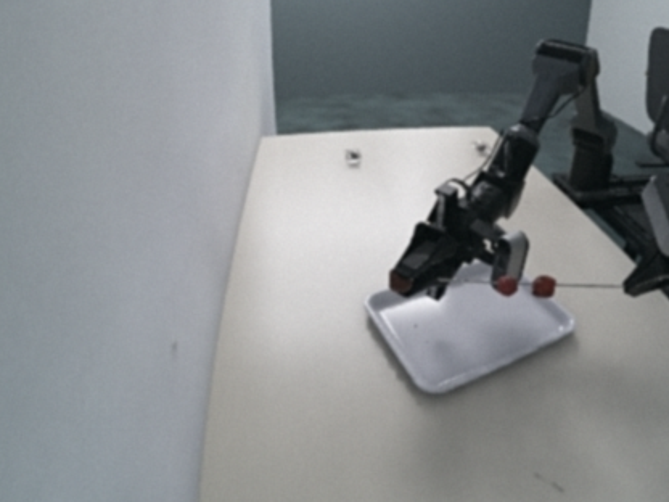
**Question:** Work out whether the point at (613, 198) or the point at (603, 369) is the more distant one.
1: the point at (613, 198) 2: the point at (603, 369)
**Answer:** 1

**Question:** Can you tell if the point at (396, 203) is more than 40 cm away from the camera?
1: No 2: Yes
**Answer:** 2

**Question:** Tell me which of the point at (594, 129) and the point at (443, 370) is more distant from the lens.
1: the point at (594, 129) 2: the point at (443, 370)
**Answer:** 1

**Question:** distance from camera to the point at (285, 467)?
1: 42 cm 2: 86 cm
**Answer:** 1

**Question:** If you measured straight from the point at (443, 370) to the point at (396, 203) with a ruler, what would you get?
1: 42 cm 2: 22 cm 3: 83 cm
**Answer:** 1

